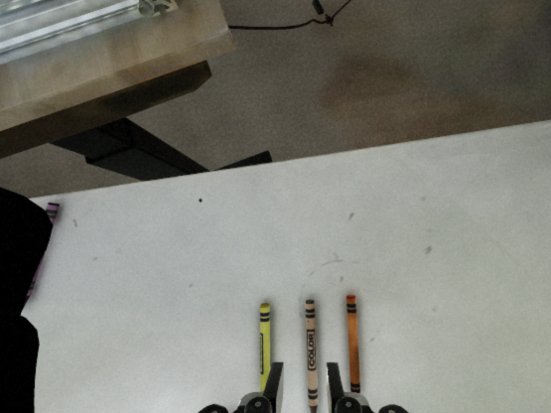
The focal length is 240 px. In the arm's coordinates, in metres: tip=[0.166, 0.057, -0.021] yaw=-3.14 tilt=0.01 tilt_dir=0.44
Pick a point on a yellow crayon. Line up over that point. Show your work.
Yellow crayon: at (264, 317)
Spot straight below the gripper: (305, 345)
Error right in the image ≈ -0.034 m
Error up in the image ≈ 0.025 m
Image right, in the arm's axes = (cos(yaw), sin(yaw)) = (cos(-3.14), sin(-3.14)) = (-1.000, -0.002)
Image up, in the arm's axes = (-sin(yaw), cos(yaw)) = (0.002, -1.000)
Move = error right * image right + error up * image up = -0.034 * (-1.000, -0.002) + 0.025 * (0.002, -1.000) = (0.034, -0.025) m
Goal = tip + move = (0.166, 0.057) + (0.034, -0.025) = (0.200, 0.032) m
Length of the move = sqrt(0.034^2 + (-0.025)^2) = 0.042 m
Lined up already (within 0.02 m)? 0.042 >= 0.02, so no
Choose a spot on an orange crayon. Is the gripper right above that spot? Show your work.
Orange crayon: at (352, 356)
Spot straight below the gripper: (305, 345)
Error right in the image ≈ 0.038 m
Error up in the image ≈ -0.005 m
Image right, in the arm's axes = (cos(yaw), sin(yaw)) = (cos(-3.14), sin(-3.14)) = (-1.000, -0.002)
Image up, in the arm's axes = (-sin(yaw), cos(yaw)) = (0.002, -1.000)
Move = error right * image right + error up * image up = 0.038 * (-1.000, -0.002) + (-0.005) * (0.002, -1.000) = (-0.038, 0.005) m
Goal = tip + move = (0.166, 0.057) + (-0.038, 0.005) = (0.128, 0.062) m
Length of the move = sqrt((-0.038)^2 + 0.005^2) = 0.038 m
Lined up (within 0.02 m)? 0.038 >= 0.02, so no
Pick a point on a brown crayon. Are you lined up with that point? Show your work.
Brown crayon: at (311, 383)
Spot straight below the gripper: (305, 345)
Error right in the image ≈ 0.004 m
Error up in the image ≈ -0.025 m
Image right, in the arm's axes = (cos(yaw), sin(yaw)) = (cos(-3.14), sin(-3.14)) = (-1.000, -0.002)
Image up, in the arm's axes = (-sin(yaw), cos(yaw)) = (0.002, -1.000)
Move = error right * image right + error up * image up = 0.004 * (-1.000, -0.002) + (-0.025) * (0.002, -1.000) = (-0.004, 0.025) m
Goal = tip + move = (0.166, 0.057) + (-0.004, 0.025) = (0.162, 0.082) m
Length of the move = sqrt((-0.004)^2 + 0.025^2) = 0.025 m
Lined up (within 0.02 m)? 0.025 >= 0.02, so no
